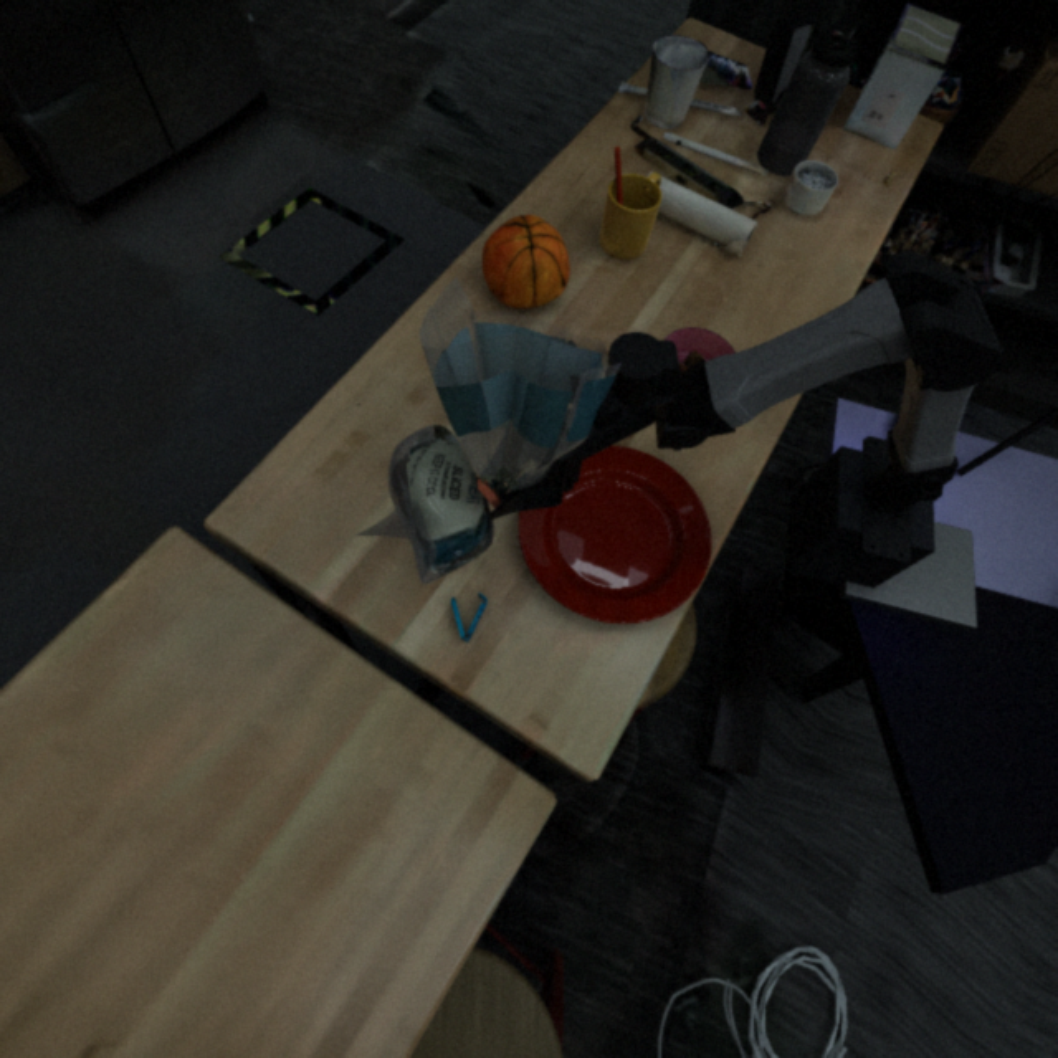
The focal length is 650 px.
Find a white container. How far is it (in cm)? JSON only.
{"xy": [815, 192], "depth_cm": 113.4}
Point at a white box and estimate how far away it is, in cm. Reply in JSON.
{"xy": [888, 118], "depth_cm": 124.9}
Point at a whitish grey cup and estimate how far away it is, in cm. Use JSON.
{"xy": [670, 58], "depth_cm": 122.0}
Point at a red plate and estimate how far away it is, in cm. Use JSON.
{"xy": [643, 541], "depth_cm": 87.4}
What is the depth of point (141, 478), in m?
1.918
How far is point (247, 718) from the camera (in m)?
0.743
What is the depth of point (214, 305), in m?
2.230
